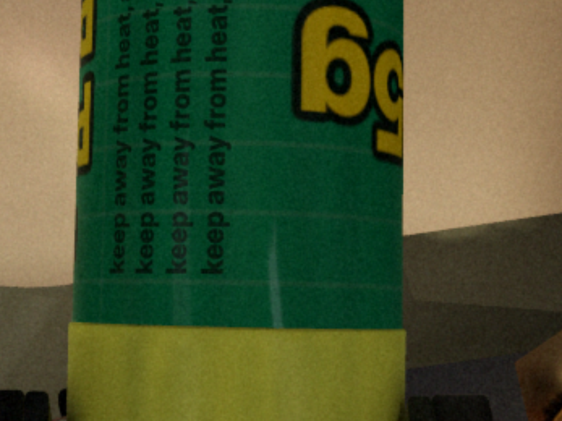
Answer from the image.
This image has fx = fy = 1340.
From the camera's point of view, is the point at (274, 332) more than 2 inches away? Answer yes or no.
yes
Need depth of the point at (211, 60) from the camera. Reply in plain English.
Depth: 4.3 inches.
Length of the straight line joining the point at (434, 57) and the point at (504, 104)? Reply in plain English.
Approximately 1.5 inches.
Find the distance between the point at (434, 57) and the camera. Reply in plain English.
Roughly 17.6 inches from the viewpoint.
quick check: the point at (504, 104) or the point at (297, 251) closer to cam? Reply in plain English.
That would be the point at (297, 251).
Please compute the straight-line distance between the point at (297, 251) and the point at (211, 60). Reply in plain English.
0.7 inches or so.
